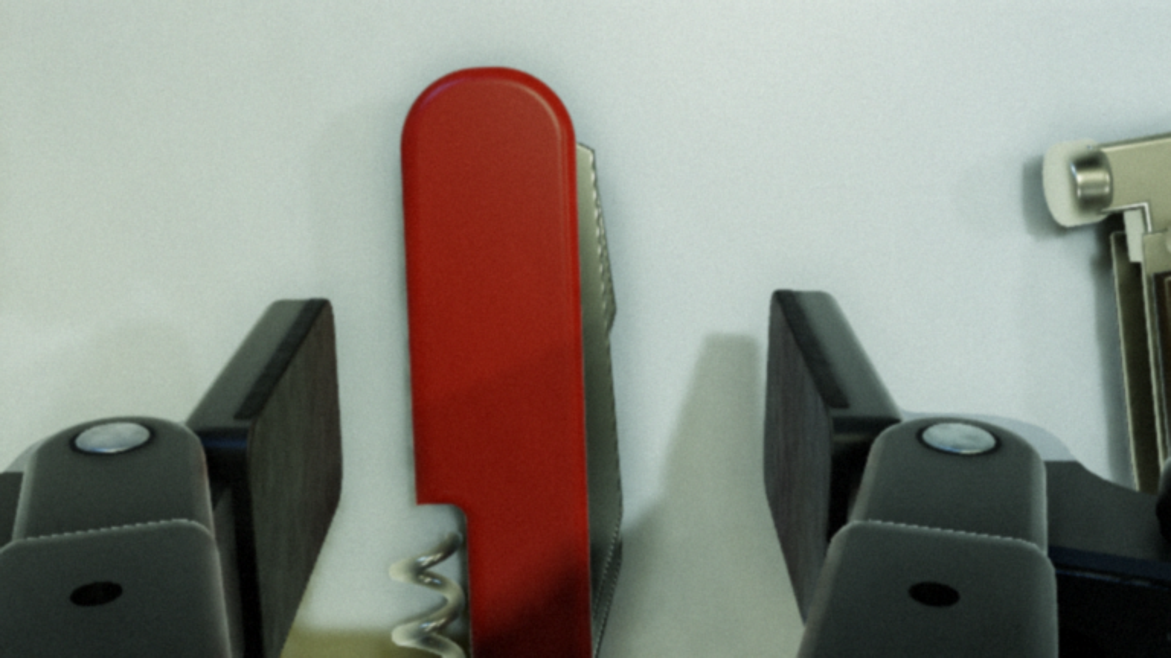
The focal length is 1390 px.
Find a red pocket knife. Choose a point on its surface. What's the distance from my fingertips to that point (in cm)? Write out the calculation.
Where the fingertips would meet: pixel (552, 390), depth ≈ 14.5 cm
Red pocket knife: pixel (534, 387), depth ≈ 15.1 cm
Forward = object depth − fingertip depth = 15.1 − 14.5 = 0.6 cm
Right of the fingertips ≈ -0.2 cm
Down from the fingertips ≈ 0.0 cm
Distance = √(forward² + right² + down²) = √(0.6² + (-0.2)² + 0.0²) = 0.6 cm
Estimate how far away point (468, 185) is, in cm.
14.9
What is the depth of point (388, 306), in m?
0.165
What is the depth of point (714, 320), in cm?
16.6
